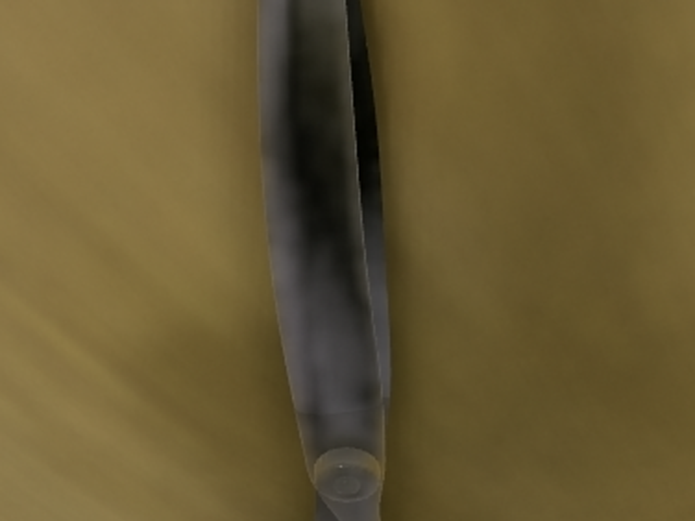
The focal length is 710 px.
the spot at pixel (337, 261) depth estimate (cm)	8.3
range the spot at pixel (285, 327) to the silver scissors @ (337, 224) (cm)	1.6
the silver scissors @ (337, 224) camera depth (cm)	8.0
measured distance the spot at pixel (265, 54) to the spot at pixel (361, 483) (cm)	6.2
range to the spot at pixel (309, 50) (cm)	6.8
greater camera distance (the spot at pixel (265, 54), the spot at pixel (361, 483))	spot at pixel (361, 483)
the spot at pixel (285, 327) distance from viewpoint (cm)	8.8
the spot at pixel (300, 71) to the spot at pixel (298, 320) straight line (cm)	3.2
